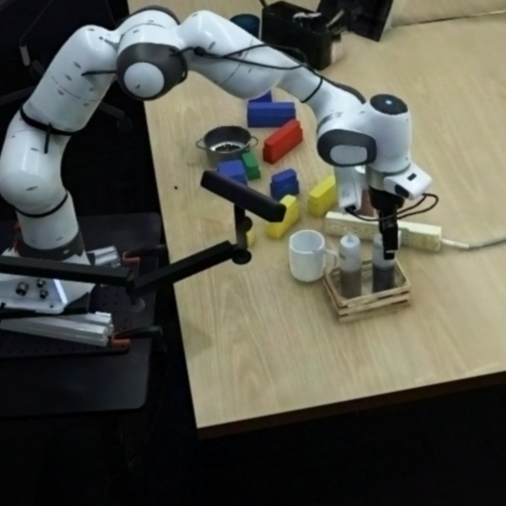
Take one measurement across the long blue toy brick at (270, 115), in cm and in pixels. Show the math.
Real size ~ 12.7 cm
Edge pixels: (247, 115), (295, 115)
Size in the image = 295 - 247 = 48 px
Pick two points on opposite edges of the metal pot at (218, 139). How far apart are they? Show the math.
Real size ~ 12.6 cm
Edge pixels: (209, 161), (242, 127)
Size in the image = sqrt((242 - 209)**2 + (161 - 127)**2) = 47 px
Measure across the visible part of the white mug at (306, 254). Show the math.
Real size ~ 9.6 cm
Edge pixels: (290, 267), (324, 242)
Size in the image = sqrt((324 - 290)**2 + (267 - 242)**2) = 42 px
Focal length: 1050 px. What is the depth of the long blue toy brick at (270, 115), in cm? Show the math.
Distance = focal length * real size / size in the image = 1050 * 12.7 / 48 = 277.8 cm
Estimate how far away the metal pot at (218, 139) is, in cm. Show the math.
Distance = focal length * real size / size in the image = 1050 * 12.6 / 47 = 281.5 cm
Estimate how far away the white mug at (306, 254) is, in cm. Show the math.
Distance = focal length * real size / size in the image = 1050 * 9.6 / 42 = 240.0 cm
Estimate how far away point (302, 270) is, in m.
2.258
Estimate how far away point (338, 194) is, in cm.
202.4
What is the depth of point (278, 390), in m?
2.051
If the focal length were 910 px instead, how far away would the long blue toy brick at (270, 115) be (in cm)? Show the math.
Distance = focal length * real size / size in the image = 910 * 12.7 / 48 = 240.8 cm
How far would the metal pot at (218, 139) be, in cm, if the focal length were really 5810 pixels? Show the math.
Distance = focal length * real size / size in the image = 5810 * 12.6 / 47 = 1557.6 cm
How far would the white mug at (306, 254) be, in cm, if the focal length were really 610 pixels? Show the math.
Distance = focal length * real size / size in the image = 610 * 9.6 / 42 = 139.4 cm
